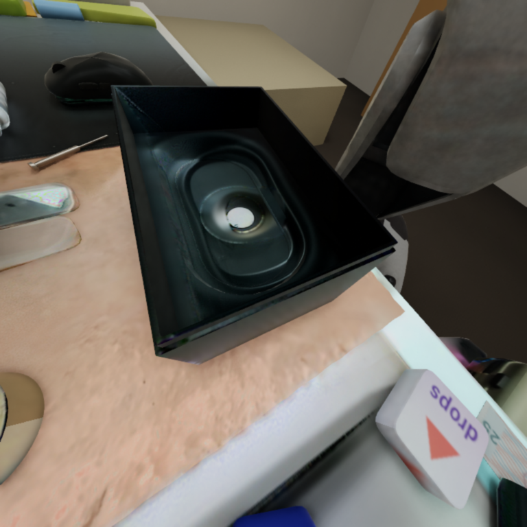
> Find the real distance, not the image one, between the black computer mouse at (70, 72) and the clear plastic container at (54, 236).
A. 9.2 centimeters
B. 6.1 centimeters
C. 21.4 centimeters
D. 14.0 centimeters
C
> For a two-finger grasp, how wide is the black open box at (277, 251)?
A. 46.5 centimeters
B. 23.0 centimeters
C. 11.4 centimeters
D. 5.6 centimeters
C
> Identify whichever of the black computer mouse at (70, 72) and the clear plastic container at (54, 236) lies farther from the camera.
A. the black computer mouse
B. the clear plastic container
A
